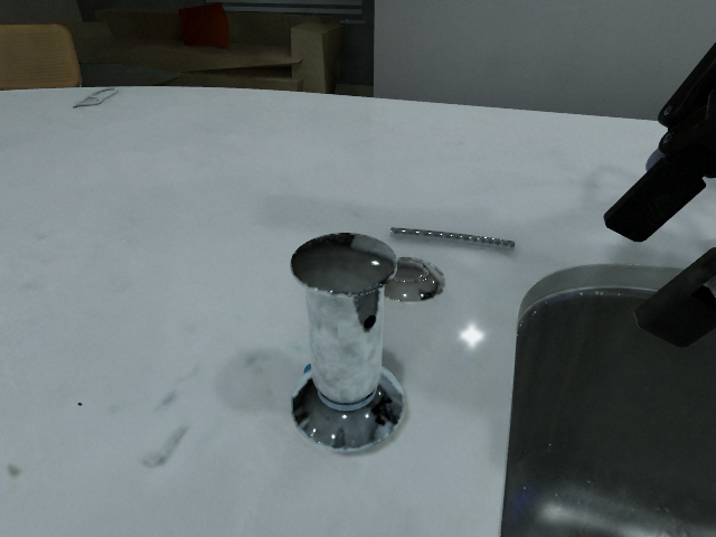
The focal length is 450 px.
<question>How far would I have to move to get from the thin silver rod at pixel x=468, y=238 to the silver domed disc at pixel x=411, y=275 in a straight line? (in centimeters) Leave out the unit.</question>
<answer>6.4</answer>
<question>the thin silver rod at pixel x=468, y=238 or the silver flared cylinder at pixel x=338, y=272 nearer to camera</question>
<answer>silver flared cylinder</answer>
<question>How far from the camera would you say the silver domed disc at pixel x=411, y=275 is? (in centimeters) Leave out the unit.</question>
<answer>27.6</answer>
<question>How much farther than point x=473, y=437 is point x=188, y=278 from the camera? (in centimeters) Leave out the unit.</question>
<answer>9.8</answer>
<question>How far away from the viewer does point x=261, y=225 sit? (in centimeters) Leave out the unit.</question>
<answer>34.5</answer>
